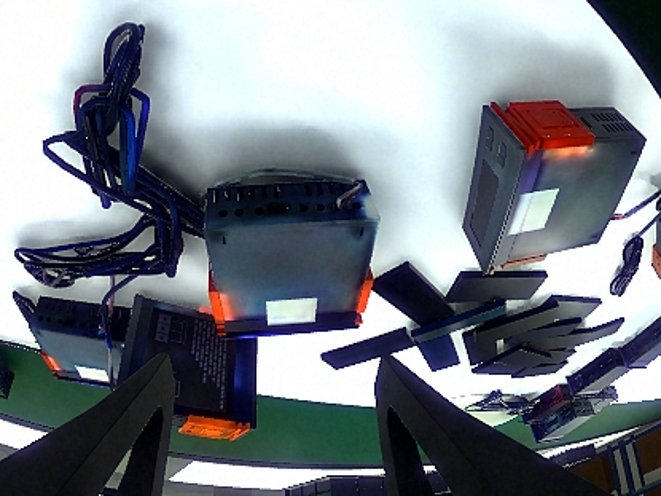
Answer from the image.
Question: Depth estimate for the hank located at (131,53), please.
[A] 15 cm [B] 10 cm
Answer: B

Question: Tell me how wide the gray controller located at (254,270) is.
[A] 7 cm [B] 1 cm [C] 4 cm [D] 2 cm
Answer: A

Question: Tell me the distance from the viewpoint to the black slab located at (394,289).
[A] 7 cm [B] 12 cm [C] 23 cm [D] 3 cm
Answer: C

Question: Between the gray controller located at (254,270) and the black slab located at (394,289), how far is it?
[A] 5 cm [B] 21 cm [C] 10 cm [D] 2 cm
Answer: C

